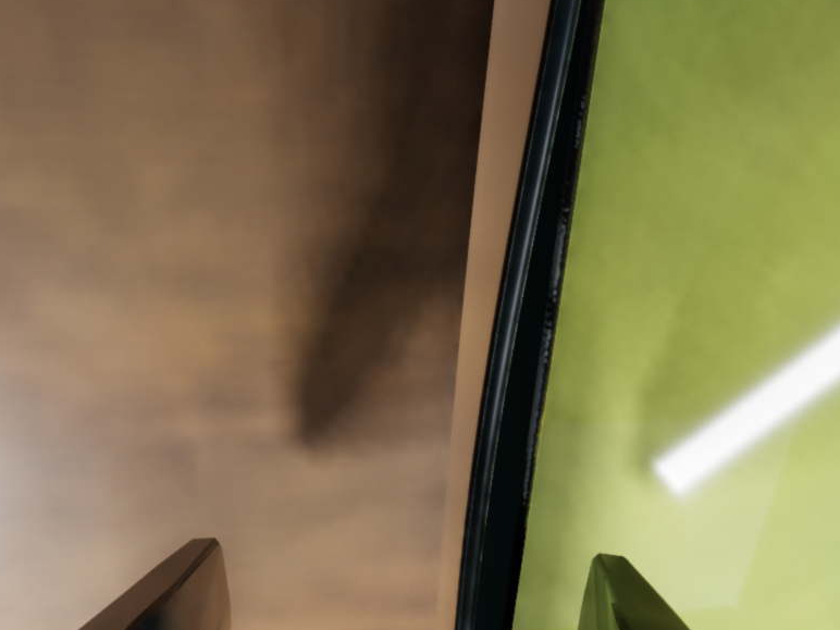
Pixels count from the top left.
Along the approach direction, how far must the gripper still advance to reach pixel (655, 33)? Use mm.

Estimated 17 mm.

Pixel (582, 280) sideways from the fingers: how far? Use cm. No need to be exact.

Around 2 cm right.

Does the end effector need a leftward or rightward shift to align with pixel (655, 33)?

Right, judging by the image.

